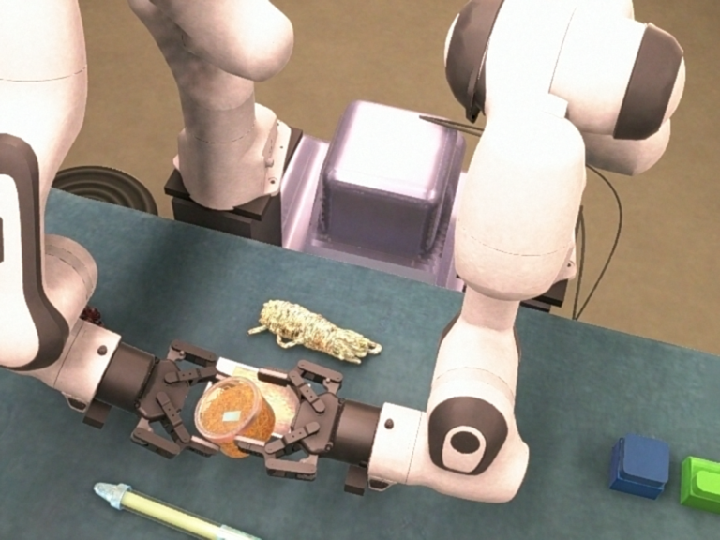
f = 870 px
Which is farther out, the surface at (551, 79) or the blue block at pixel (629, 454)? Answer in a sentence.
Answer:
The blue block at pixel (629, 454) is more distant.
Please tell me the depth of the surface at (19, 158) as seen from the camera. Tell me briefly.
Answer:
About 32.8 inches from the camera.
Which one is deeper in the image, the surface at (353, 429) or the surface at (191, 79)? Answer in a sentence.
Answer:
The surface at (191, 79) is the more distant one.
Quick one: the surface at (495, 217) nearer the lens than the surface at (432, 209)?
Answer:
yes
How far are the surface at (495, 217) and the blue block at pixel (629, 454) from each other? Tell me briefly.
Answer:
About 21.5 inches apart.
